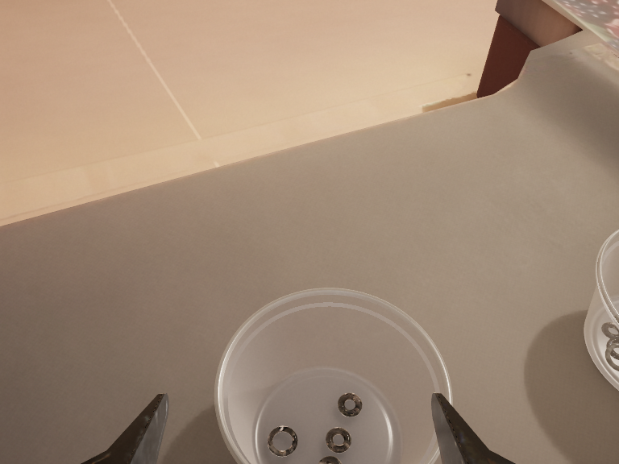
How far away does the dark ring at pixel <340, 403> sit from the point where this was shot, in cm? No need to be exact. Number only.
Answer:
33
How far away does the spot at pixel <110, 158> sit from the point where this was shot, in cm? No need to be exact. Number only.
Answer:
74
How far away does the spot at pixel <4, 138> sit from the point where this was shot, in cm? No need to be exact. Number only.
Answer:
76
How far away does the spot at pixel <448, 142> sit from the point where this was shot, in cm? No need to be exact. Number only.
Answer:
51
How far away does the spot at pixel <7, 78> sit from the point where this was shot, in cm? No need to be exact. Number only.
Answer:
85
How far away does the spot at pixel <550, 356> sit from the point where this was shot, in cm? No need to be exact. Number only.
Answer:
37
